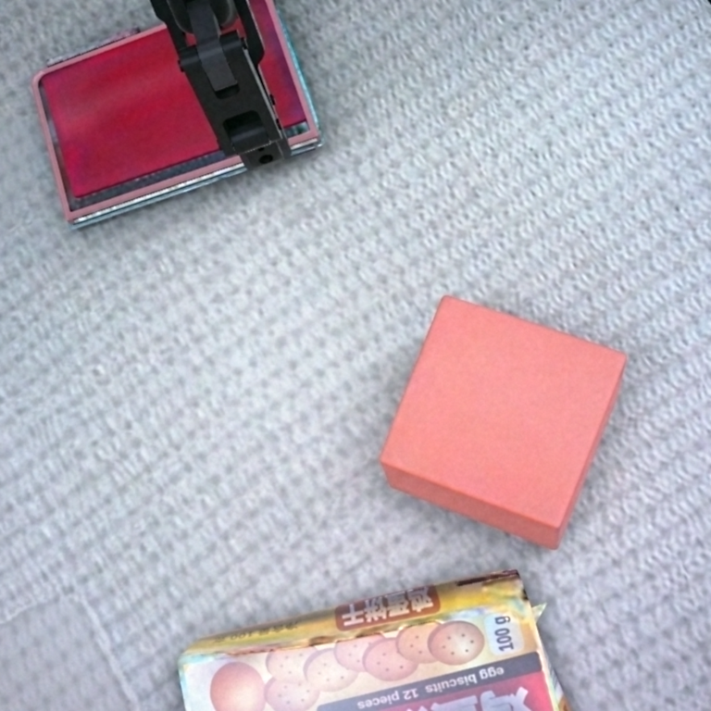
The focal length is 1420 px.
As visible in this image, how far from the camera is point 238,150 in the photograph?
1.891 ft

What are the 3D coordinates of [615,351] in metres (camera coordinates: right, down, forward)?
(0.098, -0.002, 0.534)

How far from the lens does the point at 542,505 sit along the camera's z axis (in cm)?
52.3

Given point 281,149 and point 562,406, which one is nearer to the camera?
point 562,406

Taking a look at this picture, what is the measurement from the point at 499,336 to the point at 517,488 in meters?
0.059

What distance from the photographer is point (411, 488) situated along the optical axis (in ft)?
1.895

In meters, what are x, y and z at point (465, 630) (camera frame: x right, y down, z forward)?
(0.044, 0.110, 0.568)

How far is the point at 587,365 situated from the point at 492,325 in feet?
0.129

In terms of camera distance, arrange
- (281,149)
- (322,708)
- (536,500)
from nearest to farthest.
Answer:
(536,500), (322,708), (281,149)

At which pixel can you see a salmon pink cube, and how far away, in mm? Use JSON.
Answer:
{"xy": [490, 442], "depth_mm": 532}

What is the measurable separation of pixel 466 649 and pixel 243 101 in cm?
23.4

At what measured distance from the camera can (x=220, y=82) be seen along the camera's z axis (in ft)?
1.786

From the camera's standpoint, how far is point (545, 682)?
559mm

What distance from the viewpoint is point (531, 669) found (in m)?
0.561

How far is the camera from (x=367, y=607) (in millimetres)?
583

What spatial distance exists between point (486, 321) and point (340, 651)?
145 mm

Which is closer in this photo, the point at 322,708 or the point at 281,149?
the point at 322,708

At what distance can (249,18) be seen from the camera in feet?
1.879
